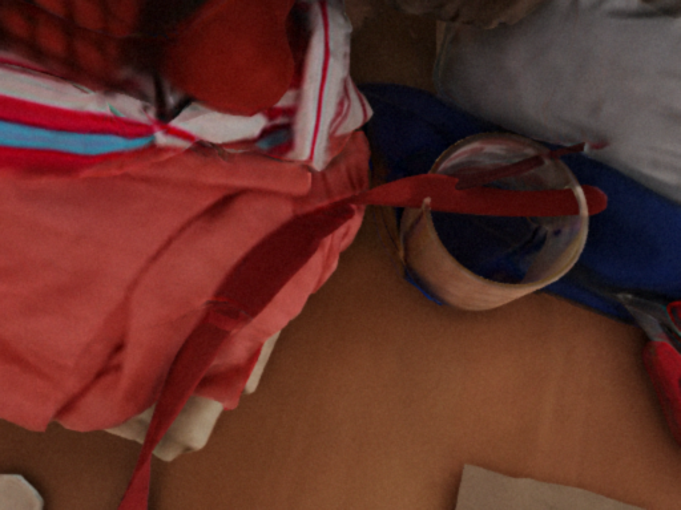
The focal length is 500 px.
Input: Depth of the red strip at (514, 202) from the viewer?
Output: I'd say 0.248 metres.
Input: Is the spot at pixel (295, 448) nearer to the camera than the spot at pixel (341, 260), or the other way round?
Output: Should be the spot at pixel (295, 448).
Input: the depth at the spot at pixel (5, 108)?
Output: The camera is 0.152 metres from the spot at pixel (5, 108).
Input: Calculate the distance from the red strip at (514, 202) to the spot at pixel (548, 201).
Output: It comes to 0.016 metres.
